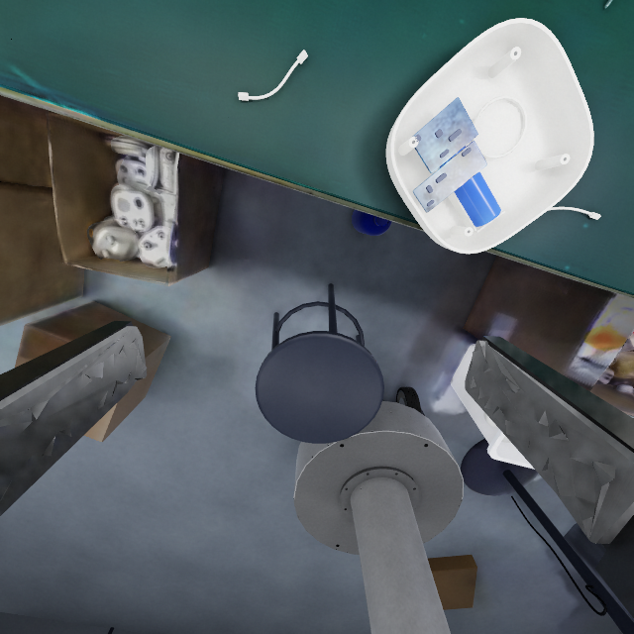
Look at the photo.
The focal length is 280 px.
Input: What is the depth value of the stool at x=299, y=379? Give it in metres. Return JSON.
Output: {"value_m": 0.632}
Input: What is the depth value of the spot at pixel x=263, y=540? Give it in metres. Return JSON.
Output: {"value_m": 1.445}
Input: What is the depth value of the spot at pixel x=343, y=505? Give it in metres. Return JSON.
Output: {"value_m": 0.886}
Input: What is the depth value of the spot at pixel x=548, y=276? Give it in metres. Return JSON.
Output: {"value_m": 0.744}
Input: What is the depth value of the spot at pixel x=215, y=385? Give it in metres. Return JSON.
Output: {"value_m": 1.136}
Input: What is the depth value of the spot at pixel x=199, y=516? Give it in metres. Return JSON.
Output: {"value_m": 1.384}
